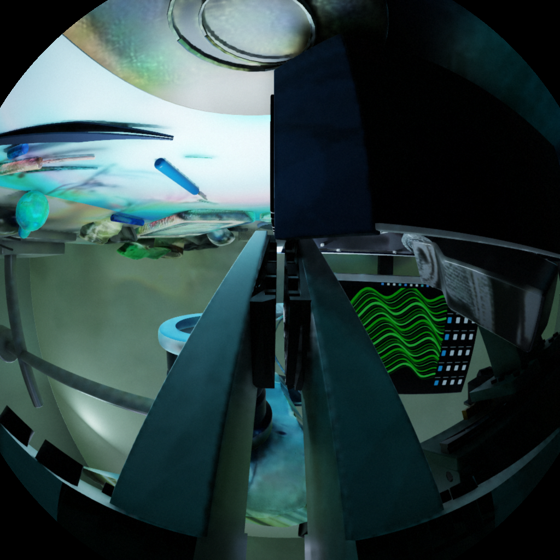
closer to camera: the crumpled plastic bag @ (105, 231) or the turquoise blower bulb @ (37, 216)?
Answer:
The turquoise blower bulb.
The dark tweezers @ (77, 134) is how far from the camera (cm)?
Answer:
6.0 centimeters.
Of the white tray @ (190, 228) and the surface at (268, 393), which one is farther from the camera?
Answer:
The white tray @ (190, 228).
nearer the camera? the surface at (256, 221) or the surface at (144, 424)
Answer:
The surface at (144, 424).
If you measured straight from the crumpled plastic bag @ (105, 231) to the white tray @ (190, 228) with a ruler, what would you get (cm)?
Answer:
15.8 centimeters.
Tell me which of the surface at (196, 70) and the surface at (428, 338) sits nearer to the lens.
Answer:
The surface at (196, 70).
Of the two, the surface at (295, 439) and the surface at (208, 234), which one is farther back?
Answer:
The surface at (208, 234).
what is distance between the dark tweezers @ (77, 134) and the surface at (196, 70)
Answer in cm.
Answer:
7.0 centimeters.
